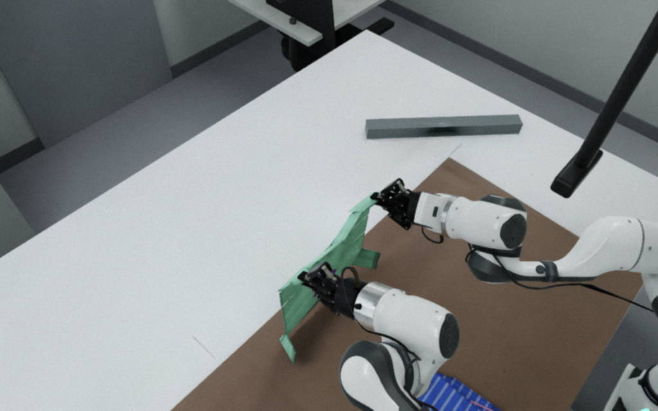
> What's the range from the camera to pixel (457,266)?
1.68m.
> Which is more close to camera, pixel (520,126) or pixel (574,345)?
Pixel (574,345).
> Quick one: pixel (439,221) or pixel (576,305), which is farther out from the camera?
Pixel (576,305).
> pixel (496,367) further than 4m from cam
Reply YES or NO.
NO.
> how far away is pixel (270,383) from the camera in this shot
1.43m.
